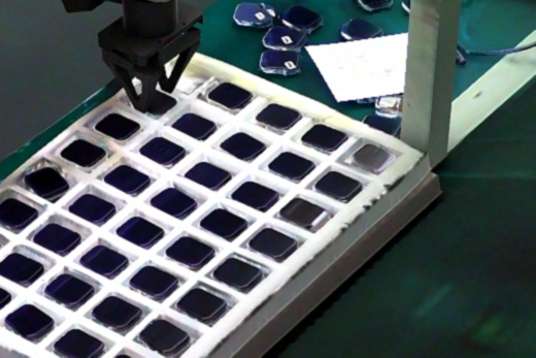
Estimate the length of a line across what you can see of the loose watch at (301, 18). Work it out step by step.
Actual span ~ 4.5 cm
Edges: (284, 11), (318, 26)
Apparent span = sqrt((318 - 284)**2 + (26 - 11)**2) = 37 px
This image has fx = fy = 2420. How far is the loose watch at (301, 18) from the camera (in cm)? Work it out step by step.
Distance = focal length * actual span / apparent span = 2420 * 4.5 / 37 = 294.3 cm
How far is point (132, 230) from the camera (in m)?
2.420
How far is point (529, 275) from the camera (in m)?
2.429
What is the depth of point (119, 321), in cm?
231.0
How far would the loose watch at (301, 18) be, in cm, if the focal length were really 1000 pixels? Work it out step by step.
Distance = focal length * actual span / apparent span = 1000 * 4.5 / 37 = 121.6 cm
